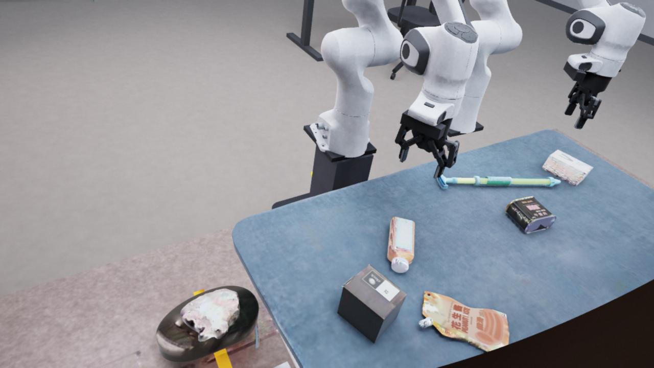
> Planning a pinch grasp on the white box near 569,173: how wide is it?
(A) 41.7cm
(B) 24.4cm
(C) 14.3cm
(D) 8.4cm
(D) 8.4cm
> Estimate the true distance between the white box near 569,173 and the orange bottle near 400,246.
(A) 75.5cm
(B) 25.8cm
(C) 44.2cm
(A) 75.5cm
